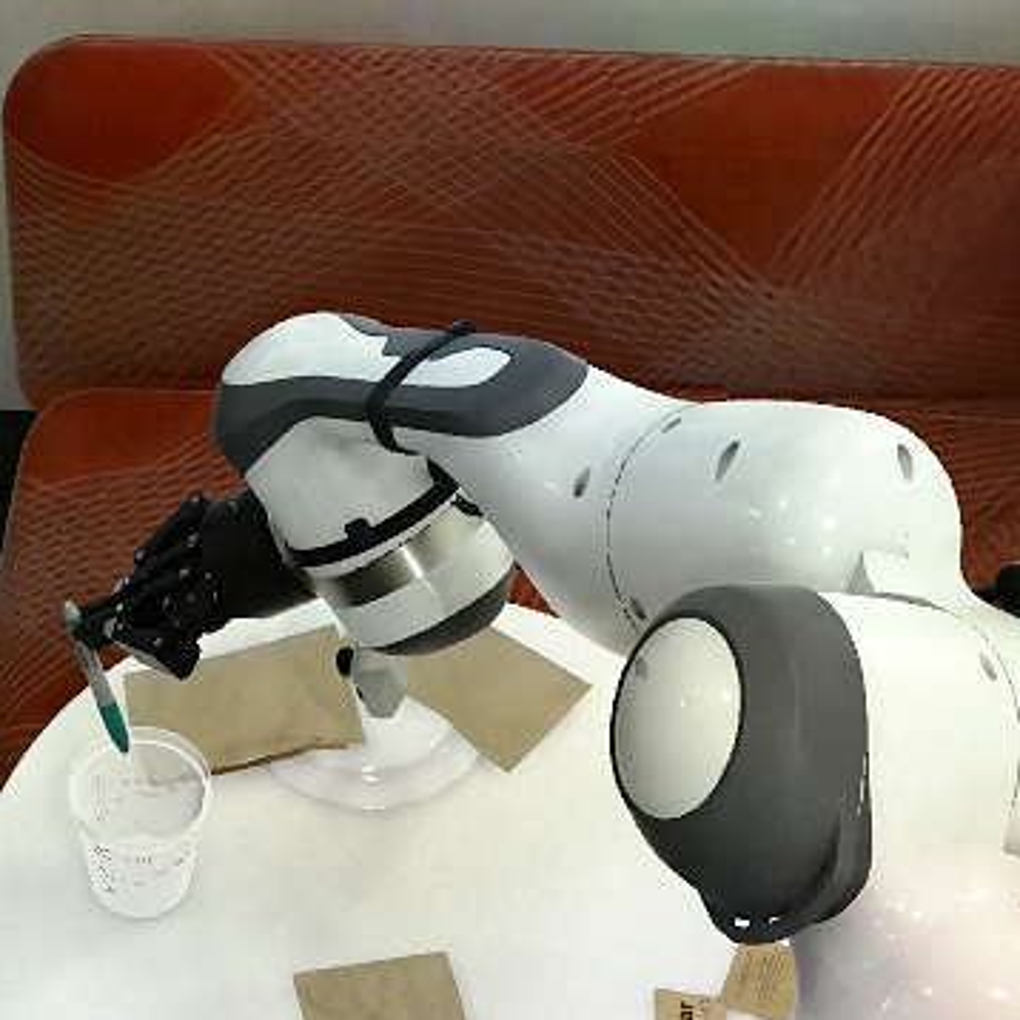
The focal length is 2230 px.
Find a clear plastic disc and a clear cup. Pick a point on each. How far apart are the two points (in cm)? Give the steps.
Clear plastic disc: at (380, 770), depth: about 159.9 cm
Clear cup: at (123, 830), depth: about 155.3 cm
Difference across the image: about 18.4 cm
Depth difference = 159.9 - 155.3 = 4.6 cm
Straight-line distance = sqrt(difference across the image^2 + depth difference^2) = sqrt(18.4^2 + 4.6^2) = 19.0 cm
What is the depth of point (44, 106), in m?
2.071
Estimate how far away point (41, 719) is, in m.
1.970
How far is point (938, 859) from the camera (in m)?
0.724
